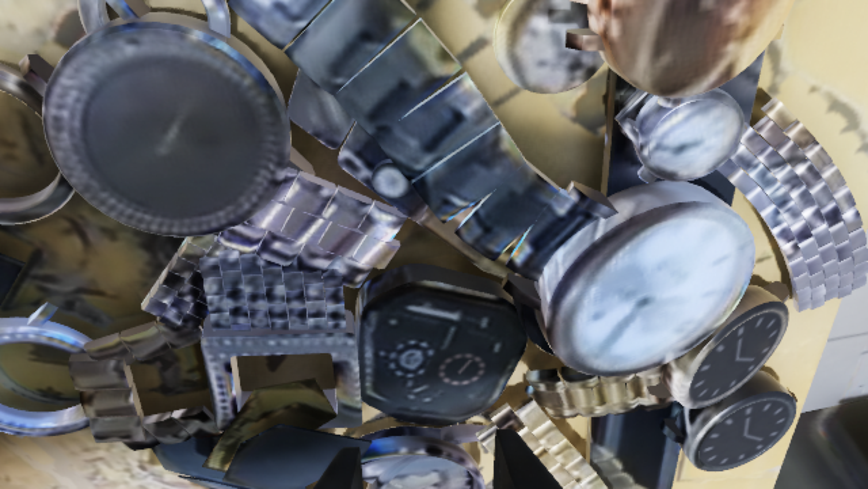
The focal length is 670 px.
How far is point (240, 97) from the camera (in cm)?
11.6
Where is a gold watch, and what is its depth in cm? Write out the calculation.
Pixel: (689, 386)
Opposite edges: (549, 415), (787, 322)
Span in the image = sqrt((787 - 549)**2 + (415 - 322)**2) = 256 px
Physical span ~ 6.6 cm
Depth = focal length * physical span / span in the image = 670 * 6.6 / 256 = 17.3 cm
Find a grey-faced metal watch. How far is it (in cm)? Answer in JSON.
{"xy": [122, 132], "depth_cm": 11.7}
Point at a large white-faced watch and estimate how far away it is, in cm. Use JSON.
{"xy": [677, 254], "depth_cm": 13.6}
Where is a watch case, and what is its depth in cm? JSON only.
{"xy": [65, 342], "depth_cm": 15.3}
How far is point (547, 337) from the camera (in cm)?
14.2
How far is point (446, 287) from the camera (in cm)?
15.1
